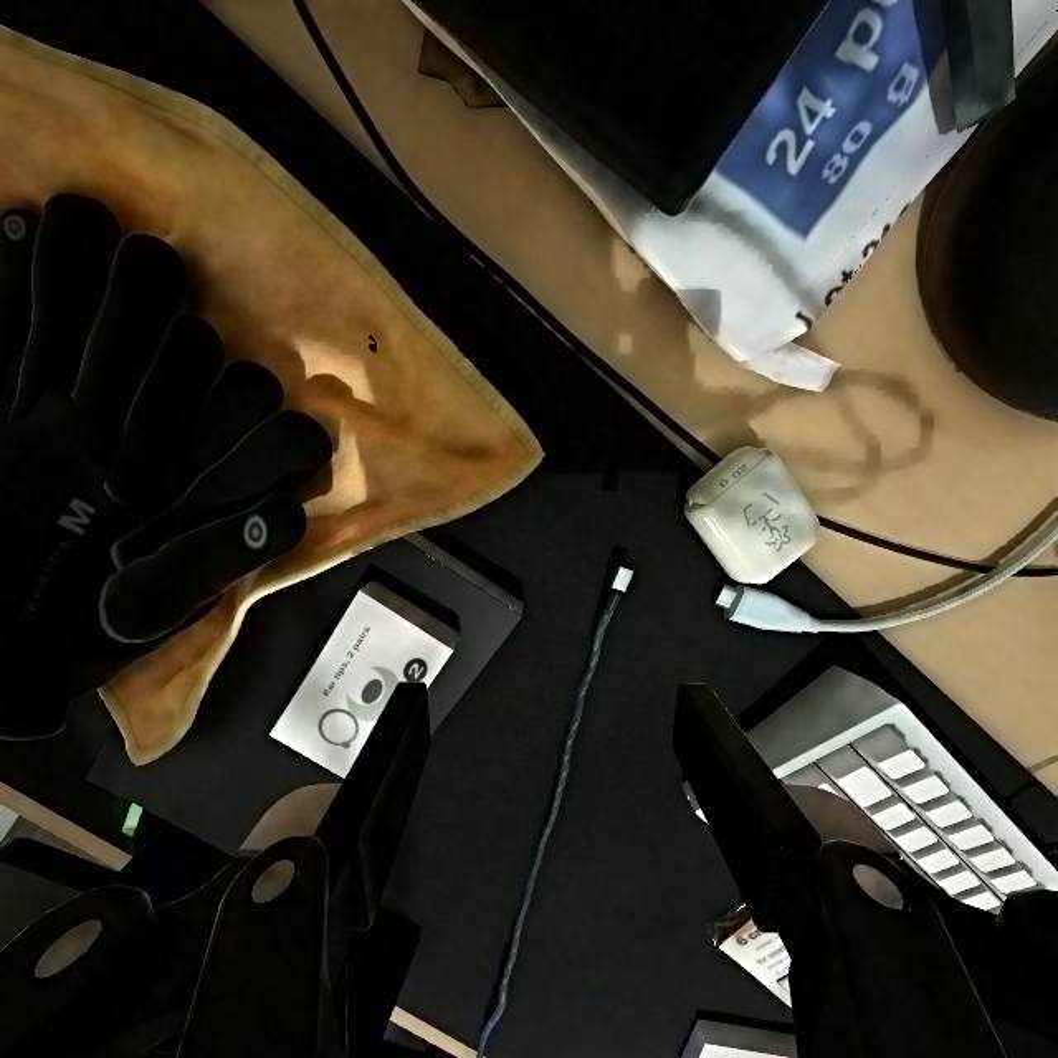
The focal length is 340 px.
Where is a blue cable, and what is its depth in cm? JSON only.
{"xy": [619, 576], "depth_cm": 16.6}
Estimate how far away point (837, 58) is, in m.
0.120
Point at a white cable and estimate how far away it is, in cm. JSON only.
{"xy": [748, 602], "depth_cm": 17.4}
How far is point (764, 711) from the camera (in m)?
0.195
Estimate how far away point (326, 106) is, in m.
0.145
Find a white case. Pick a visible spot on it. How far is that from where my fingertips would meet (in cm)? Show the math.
Where the fingertips would meet: pixel (550, 700), depth ≈ 9.7 cm
White case: pixel (757, 493), depth ≈ 15.0 cm
Ahead = object depth − fingertip depth = 15.0 − 9.7 = 5.3 cm
Right of the fingertips ≈ 9.6 cm
Down from the fingertips ≈ -6.4 cm
Total distance = √(ahead² + right² + down²) = √(5.3² + 9.6² + (-6.4)²) = 12.7 cm
